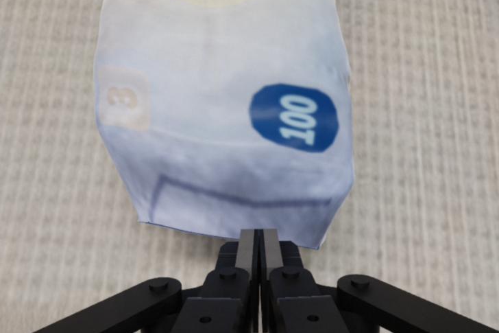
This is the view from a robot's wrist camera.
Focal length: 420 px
### On which side, left or right, of the fingers is pixel x=365, y=84?
right

### In the gripper frame, how far must I translate up or down so I'm aligned with pixel x=365, y=84 (cm)? Just the number. Positive means down.
-6.2

### What's the forward offset of pixel x=365, y=84 from the fingertips along the tool axis (cm)? Just the number.
12.5

### Is the gap between the fingertips and pixel x=288, y=90 smaller than 3 cm? (Y/N)
N

